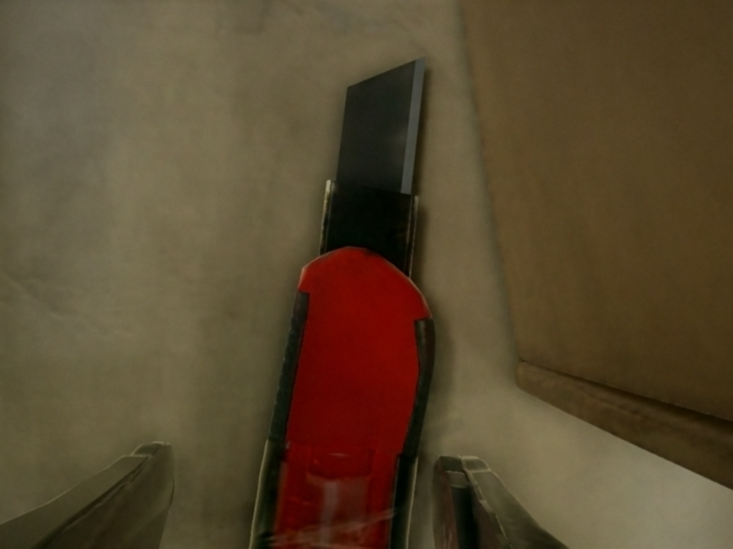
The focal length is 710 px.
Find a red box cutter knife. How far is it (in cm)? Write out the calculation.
Pixel: (381, 339)
Opposite edges: (294, 296), (431, 316)
Apparent span = √((431 − 294)² + (316 − 296)²) = 138 px
Physical span ≈ 2.9 cm
Depth = focal length × physical span / apparent span = 710 × 2.9 / 138 = 14.9 cm
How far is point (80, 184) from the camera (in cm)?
16.4
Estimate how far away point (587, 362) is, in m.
0.11
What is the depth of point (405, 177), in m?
0.16
